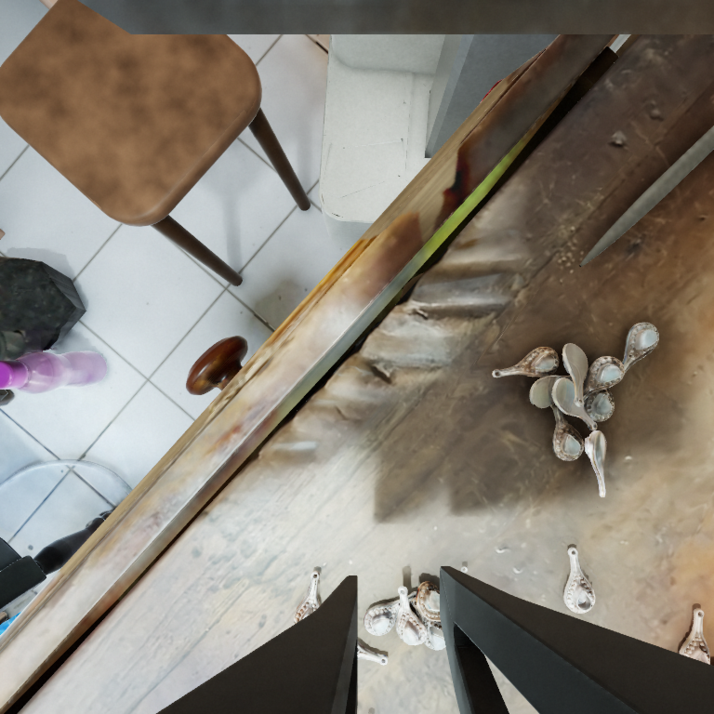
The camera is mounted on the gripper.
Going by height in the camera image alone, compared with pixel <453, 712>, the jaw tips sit higher.
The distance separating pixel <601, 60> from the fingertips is 244 millimetres.
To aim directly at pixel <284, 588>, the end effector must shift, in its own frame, down.
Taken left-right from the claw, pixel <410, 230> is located 14 millimetres right.
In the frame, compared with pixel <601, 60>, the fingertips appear lower.
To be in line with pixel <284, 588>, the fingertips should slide 37 millimetres left.
